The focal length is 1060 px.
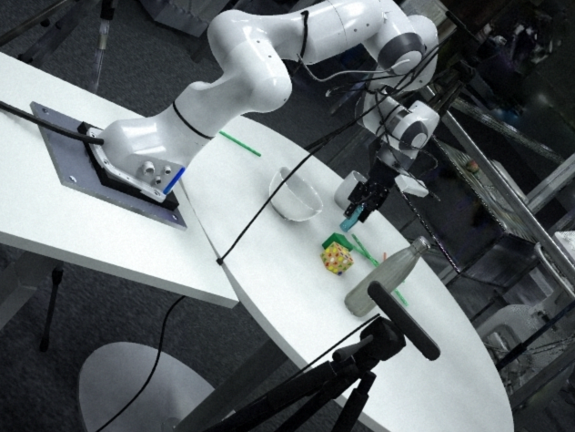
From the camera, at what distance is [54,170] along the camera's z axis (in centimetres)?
203.6

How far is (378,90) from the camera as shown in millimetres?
2477

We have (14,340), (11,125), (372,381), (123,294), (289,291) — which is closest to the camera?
(372,381)

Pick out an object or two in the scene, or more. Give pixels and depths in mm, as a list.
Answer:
- grey metal bottle [390, 278]: 2546 mm
- patterned cube [334, 259]: 2678 mm

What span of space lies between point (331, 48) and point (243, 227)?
0.538m

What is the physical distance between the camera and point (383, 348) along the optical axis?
6.072ft

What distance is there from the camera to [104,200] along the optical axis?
209.2cm

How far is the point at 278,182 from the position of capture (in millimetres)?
2676

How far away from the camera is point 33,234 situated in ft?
5.983

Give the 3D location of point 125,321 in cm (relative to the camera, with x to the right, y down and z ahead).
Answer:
(-50.4, 32.6, 329.7)

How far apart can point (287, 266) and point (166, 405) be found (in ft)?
2.676

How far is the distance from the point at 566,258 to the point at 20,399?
2.257 metres

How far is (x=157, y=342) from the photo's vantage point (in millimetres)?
3348

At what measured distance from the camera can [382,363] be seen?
99.14 inches

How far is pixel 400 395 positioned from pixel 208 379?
1.084 metres

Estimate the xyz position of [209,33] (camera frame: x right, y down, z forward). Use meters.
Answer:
(-0.159, -0.373, 2.174)

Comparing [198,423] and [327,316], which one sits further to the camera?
[198,423]
